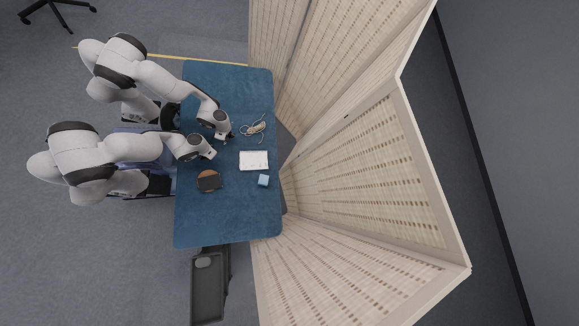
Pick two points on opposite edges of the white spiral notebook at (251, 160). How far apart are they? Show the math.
Physical span ≈ 21.1 cm
Endpoints: (239, 160), (267, 160)
Span in the image = 267 − 239 = 28 px
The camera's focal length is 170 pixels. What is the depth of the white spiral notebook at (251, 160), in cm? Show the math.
Depth = focal length × physical span ÷ span in the image = 170 × 21.1 ÷ 28 = 128.1 cm
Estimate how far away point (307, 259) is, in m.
0.735
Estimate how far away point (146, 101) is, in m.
1.069
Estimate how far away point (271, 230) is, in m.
1.240
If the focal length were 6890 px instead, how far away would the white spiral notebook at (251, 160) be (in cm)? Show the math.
Depth = focal length × physical span ÷ span in the image = 6890 × 21.1 ÷ 28 = 5192.1 cm
